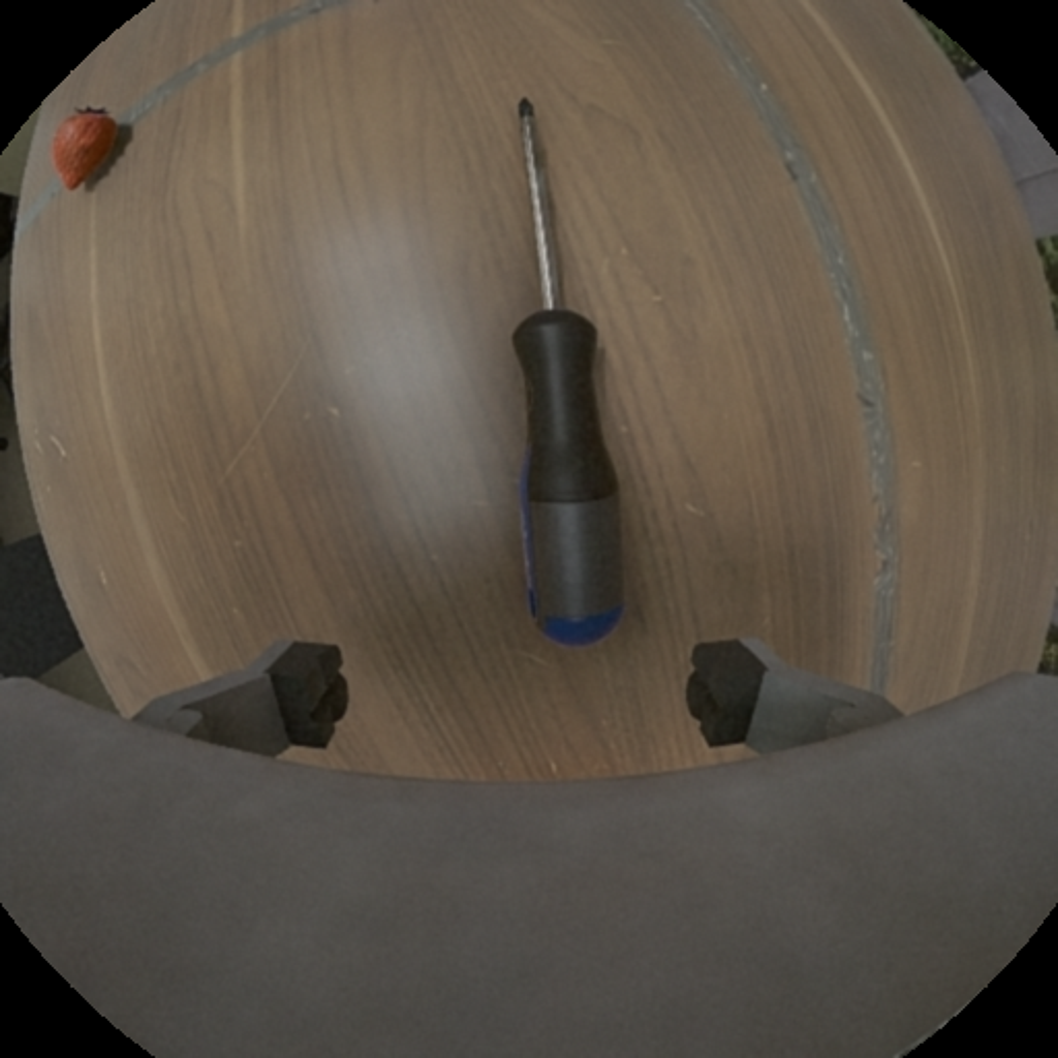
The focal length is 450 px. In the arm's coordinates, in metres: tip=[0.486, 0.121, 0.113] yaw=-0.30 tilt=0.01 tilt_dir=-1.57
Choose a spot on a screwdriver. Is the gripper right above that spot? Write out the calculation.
Screwdriver: pixel (561, 569)
Where the gripper would land: (516, 563)
Error right in the image ≈ 0.013 m
Error up in the image ≈ 0.009 m
Image right, in the arm's axes = (cos(yaw), sin(yaw)) = (cos(-0.30), sin(-0.30)) = (0.955, -0.296)
Image up, in the arm's axes = (-sin(yaw), cos(yaw)) = (0.296, 0.955)
Move = error right * image right + error up * image up = 0.013 * (0.955, -0.296) + 0.009 * (0.296, 0.955) = (0.015, 0.005) m
New position = tip + move = (0.486, 0.121) + (0.015, 0.005) = (0.501, 0.126) m
Distance to move = sqrt(0.015^2 + 0.005^2) = 0.016 m
Lined up (within 0.02 m)? 0.016 < 0.02, so yes
